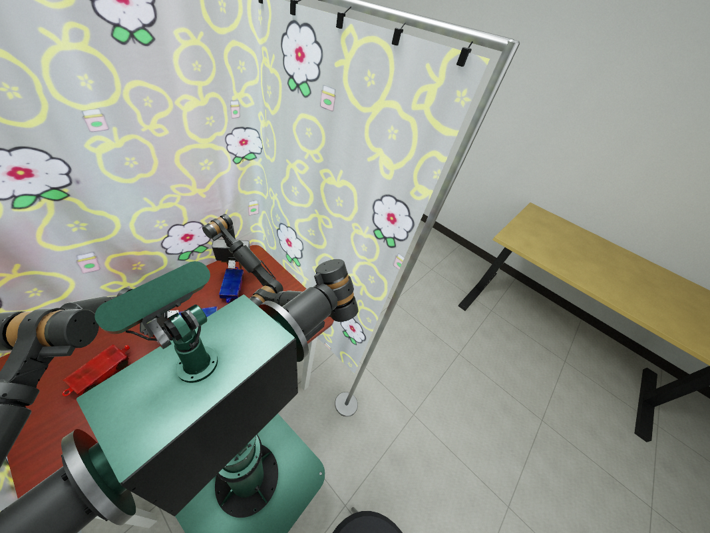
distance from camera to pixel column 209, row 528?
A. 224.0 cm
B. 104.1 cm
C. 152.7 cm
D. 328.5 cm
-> B
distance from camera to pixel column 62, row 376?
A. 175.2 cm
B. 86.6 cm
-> B
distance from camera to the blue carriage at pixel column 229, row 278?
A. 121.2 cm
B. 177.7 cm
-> A
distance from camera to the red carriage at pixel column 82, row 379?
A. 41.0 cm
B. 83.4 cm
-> B
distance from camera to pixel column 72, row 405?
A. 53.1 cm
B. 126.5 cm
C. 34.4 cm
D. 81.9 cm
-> D
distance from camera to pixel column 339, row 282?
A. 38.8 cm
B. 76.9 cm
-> B
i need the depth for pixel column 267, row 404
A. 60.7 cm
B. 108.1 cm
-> A
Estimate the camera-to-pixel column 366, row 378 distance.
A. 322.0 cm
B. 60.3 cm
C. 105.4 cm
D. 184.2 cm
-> D
